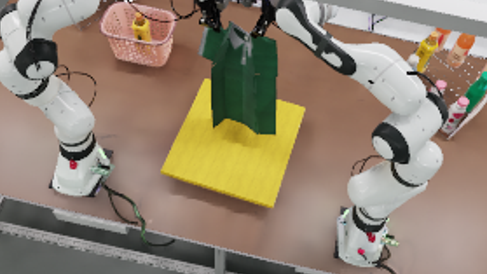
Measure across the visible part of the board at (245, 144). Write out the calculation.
Actual span ≈ 42.0 cm
Endpoints: (183, 125), (287, 158)
Span in the image = sqrt((287 - 183)^2 + (158 - 125)^2) = 109 px
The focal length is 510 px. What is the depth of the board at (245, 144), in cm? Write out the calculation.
Depth = focal length * actual span / span in the image = 510 * 42.0 / 109 = 196.5 cm
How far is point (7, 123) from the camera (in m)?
1.971
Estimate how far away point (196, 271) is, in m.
2.311
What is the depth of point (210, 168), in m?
1.861
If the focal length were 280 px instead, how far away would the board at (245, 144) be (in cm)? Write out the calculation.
Depth = focal length * actual span / span in the image = 280 * 42.0 / 109 = 107.9 cm
